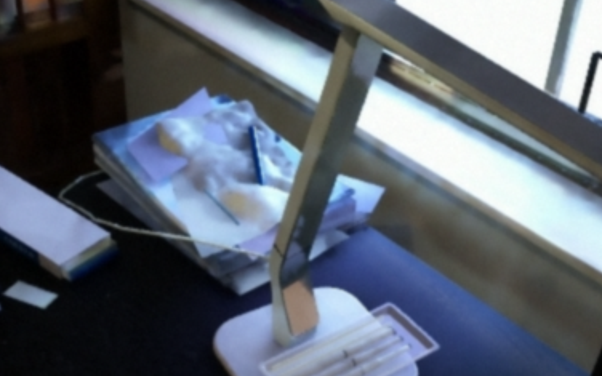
The range from the camera to the spot at [7, 88] is one hundred sixty-eight centimetres.
The range from the camera to the clear tray at [319, 351] is ninety-five centimetres.
The range from the camera to the desk lamp at [269, 325] is ninety-nine centimetres.
